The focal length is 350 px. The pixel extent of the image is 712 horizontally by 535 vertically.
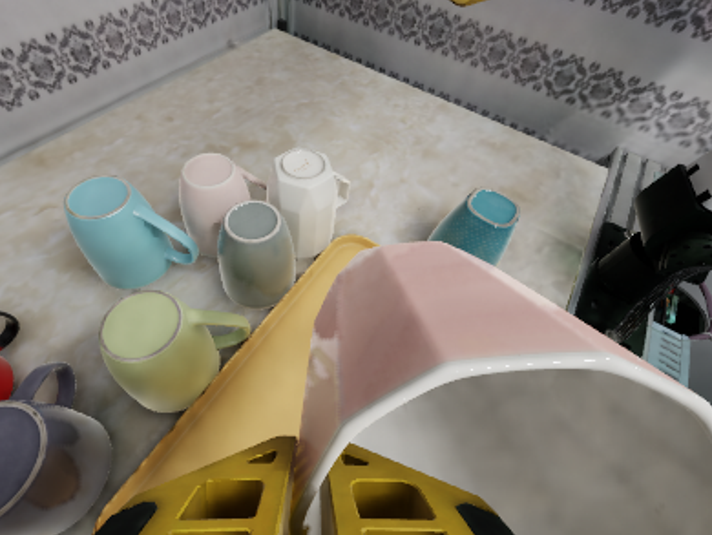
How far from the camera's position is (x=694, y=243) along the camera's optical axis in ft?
1.162

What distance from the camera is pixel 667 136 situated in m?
0.619

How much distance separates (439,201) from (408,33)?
0.409m

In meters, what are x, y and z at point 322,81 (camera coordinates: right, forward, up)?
(-0.068, 0.644, 0.352)

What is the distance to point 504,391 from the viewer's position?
140 millimetres

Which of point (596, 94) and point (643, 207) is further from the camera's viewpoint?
point (596, 94)

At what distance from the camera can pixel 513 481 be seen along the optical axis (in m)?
0.119

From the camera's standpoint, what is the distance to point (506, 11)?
600 millimetres

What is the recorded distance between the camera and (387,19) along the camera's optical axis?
2.267ft

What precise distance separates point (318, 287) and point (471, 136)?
1.326ft

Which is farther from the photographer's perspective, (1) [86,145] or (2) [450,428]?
(1) [86,145]

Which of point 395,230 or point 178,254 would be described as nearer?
point 178,254

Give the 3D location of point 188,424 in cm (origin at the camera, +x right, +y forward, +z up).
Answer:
(-15.0, 30.1, -13.8)

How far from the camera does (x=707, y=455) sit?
7.1 centimetres

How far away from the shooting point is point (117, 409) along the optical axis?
29.9 cm

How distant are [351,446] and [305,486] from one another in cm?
1.6

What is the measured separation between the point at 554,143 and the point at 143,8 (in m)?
0.760
